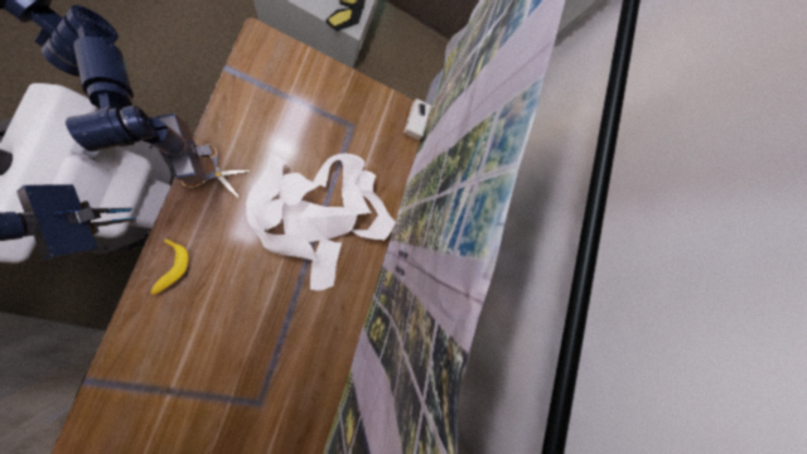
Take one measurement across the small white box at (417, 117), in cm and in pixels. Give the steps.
Physical size ~ 14.5 cm
Edges: (412, 137), (422, 102)
Size in the image = sqrt((422 - 412)**2 + (137 - 102)**2) = 36 px
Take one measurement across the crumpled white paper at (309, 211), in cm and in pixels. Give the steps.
Physical size ~ 46.8 cm
Edges: (268, 250), (364, 161)
Size in the image = sqrt((364 - 268)**2 + (250 - 161)**2) = 131 px
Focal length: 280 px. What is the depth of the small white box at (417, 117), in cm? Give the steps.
Distance = focal length * physical size / size in the image = 280 * 14.5 / 36 = 112.8 cm
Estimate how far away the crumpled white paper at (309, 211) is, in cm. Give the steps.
Distance = focal length * physical size / size in the image = 280 * 46.8 / 131 = 100.0 cm
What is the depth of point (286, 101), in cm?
101.1
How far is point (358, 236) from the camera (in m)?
1.068
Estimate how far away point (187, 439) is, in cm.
87.0
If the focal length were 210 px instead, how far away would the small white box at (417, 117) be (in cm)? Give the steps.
Distance = focal length * physical size / size in the image = 210 * 14.5 / 36 = 84.6 cm
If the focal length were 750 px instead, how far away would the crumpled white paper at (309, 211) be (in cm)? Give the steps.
Distance = focal length * physical size / size in the image = 750 * 46.8 / 131 = 267.9 cm
